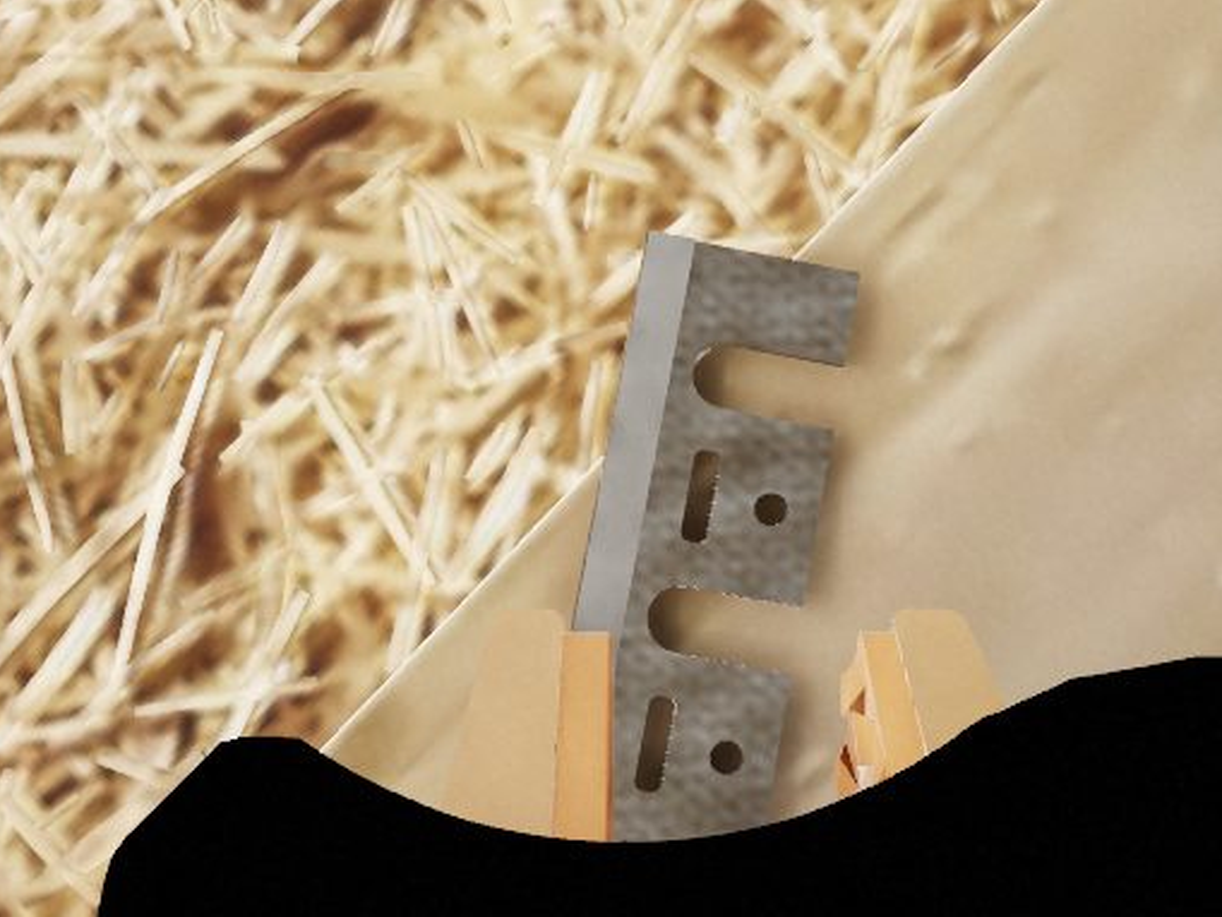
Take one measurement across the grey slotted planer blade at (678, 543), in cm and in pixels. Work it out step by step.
Physical size ~ 2.5 cm
Endpoints: (588, 528), (809, 566)
Size in the image = sqrt((809 - 588)**2 + (566 - 528)**2) = 224 px
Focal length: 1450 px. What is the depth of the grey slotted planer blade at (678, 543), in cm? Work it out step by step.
Distance = focal length * physical size / size in the image = 1450 * 2.5 / 224 = 16.2 cm
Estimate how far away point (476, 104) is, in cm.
23.6
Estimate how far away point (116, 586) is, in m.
0.23
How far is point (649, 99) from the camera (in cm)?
23.4
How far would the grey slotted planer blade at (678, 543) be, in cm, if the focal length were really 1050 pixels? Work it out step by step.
Distance = focal length * physical size / size in the image = 1050 * 2.5 / 224 = 11.7 cm
